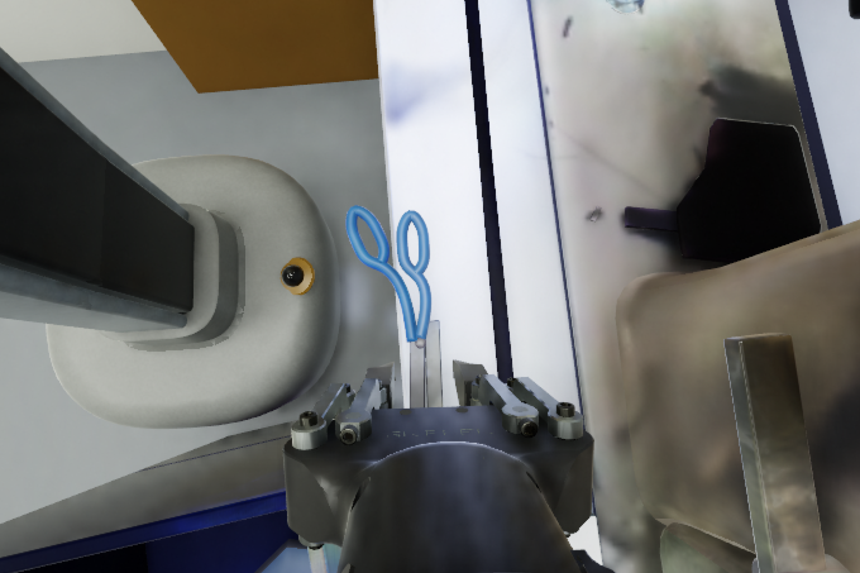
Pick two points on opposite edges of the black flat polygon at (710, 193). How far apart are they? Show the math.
True span ≈ 12.8 cm
Endpoints: (624, 215), (807, 169)
Span in the image = sqrt((807 - 624)^2 + (215 - 169)^2) = 189 px
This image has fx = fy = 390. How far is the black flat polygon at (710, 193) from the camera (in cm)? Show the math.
Depth = focal length * true span / span in the image = 390 * 12.8 / 189 = 26.4 cm
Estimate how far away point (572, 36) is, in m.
0.284
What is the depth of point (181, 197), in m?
0.762
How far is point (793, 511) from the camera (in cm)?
12.4
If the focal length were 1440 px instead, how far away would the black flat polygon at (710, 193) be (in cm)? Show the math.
Depth = focal length * true span / span in the image = 1440 * 12.8 / 189 = 97.5 cm
